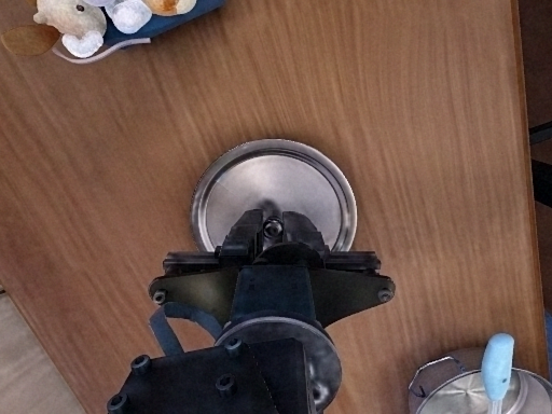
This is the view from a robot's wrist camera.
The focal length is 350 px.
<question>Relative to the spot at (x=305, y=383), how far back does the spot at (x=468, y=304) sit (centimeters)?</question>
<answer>16.3 cm</answer>
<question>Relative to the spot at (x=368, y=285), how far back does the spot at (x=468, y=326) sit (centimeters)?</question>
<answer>10.7 cm</answer>
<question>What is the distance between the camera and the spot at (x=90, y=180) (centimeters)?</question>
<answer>22.0 cm</answer>
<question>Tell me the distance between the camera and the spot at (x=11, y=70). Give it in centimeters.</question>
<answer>20.0 cm</answer>
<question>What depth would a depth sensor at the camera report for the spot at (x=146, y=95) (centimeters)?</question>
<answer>20.3 cm</answer>
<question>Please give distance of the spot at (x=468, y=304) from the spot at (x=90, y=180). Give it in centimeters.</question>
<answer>26.5 cm</answer>
